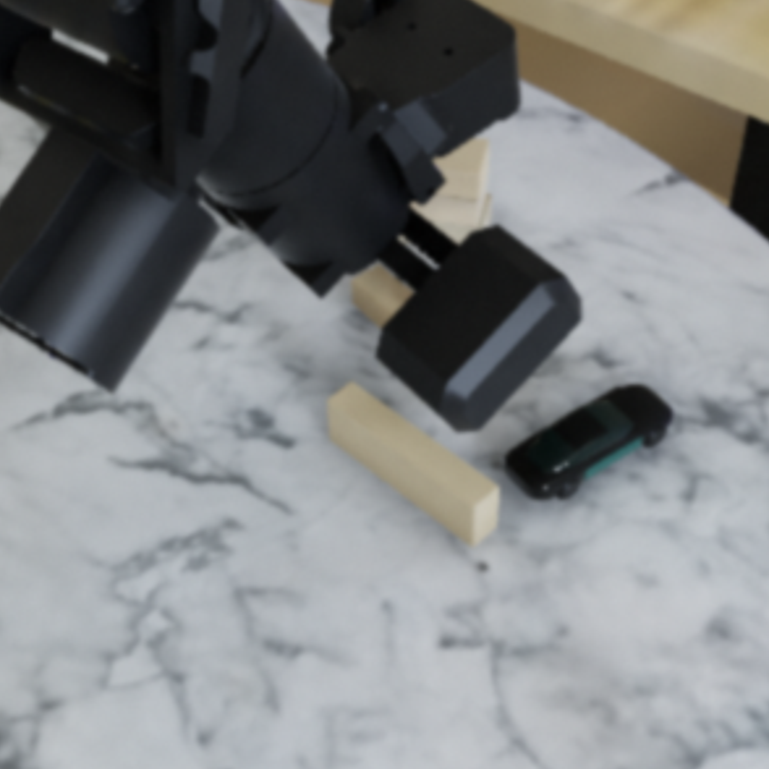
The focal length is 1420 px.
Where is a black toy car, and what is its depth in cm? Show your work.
Pixel: (555, 469)
Endpoints: (570, 411), (605, 468)
Size in the image = sqrt((605 - 570)**2 + (468 - 411)**2) = 67 px
Real size ~ 2.5 cm
Distance = focal length * real size / size in the image = 1420 * 2.5 / 67 = 53.0 cm
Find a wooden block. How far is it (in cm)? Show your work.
Pixel: (383, 456)
Endpoints: (329, 400), (496, 525)
Size in the image = sqrt((496 - 329)**2 + (525 - 400)**2) = 209 px
Real size ~ 7.8 cm
Distance = focal length * real size / size in the image = 1420 * 7.8 / 209 = 53.0 cm
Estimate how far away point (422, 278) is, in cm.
48.3
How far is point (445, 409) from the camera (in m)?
0.462
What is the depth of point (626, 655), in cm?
48.6
